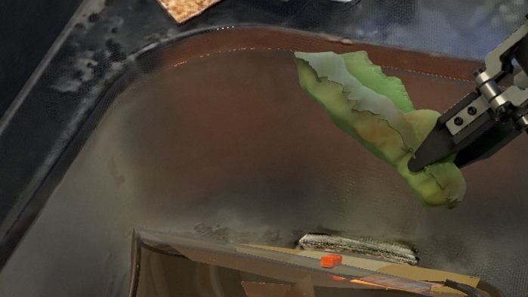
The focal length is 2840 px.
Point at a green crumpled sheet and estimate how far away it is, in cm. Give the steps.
Pixel: (356, 112)
Edge pixels: (318, 52), (465, 193)
Span in the image = √((465 - 318)² + (193 - 52)²) = 204 px
Physical span ≈ 12.1 cm
Depth = focal length × physical span / span in the image = 2840 × 12.1 / 204 = 168.5 cm
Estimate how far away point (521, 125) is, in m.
1.672
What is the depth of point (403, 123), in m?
1.656
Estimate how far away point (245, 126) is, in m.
1.932
